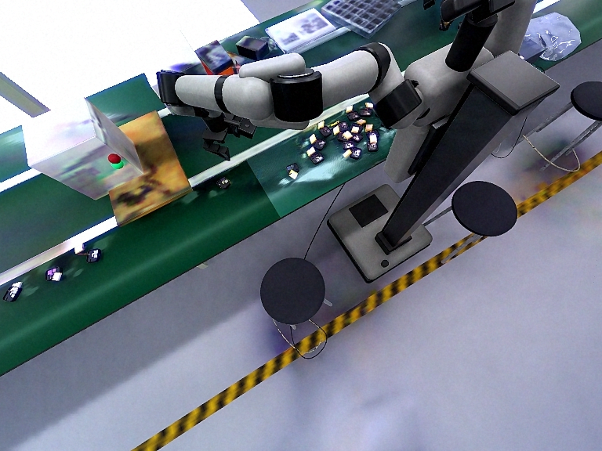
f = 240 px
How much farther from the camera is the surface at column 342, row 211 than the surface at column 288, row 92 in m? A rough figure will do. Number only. 1.12
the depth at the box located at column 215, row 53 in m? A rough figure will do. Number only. 1.16
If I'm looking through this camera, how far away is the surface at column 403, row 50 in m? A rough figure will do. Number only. 1.16
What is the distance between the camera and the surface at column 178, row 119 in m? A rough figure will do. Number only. 1.15
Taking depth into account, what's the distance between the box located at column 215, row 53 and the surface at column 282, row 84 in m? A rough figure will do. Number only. 1.05
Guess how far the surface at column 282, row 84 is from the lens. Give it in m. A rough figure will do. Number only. 0.37
